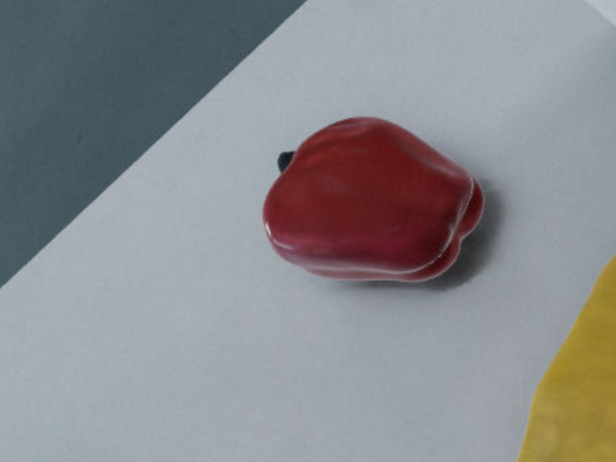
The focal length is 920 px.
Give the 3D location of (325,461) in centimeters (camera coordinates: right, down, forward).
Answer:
(0.7, 8.8, 35.3)

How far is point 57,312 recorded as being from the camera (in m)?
0.50

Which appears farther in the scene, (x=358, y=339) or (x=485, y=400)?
(x=358, y=339)

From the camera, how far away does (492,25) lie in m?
0.38

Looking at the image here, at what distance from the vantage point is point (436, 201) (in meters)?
0.31

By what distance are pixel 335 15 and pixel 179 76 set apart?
1435 millimetres

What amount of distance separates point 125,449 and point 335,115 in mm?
181

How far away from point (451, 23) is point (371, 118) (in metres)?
0.08

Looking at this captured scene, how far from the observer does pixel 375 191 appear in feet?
1.03

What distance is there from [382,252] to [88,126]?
176.1 cm

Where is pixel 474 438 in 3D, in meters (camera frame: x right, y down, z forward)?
(0.057, 0.071, 0.318)

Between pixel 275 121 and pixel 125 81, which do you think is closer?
pixel 275 121

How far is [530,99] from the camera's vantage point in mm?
356

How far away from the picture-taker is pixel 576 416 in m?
0.23

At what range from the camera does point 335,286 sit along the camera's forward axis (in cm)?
38.2

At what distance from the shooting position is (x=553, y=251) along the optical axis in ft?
1.07
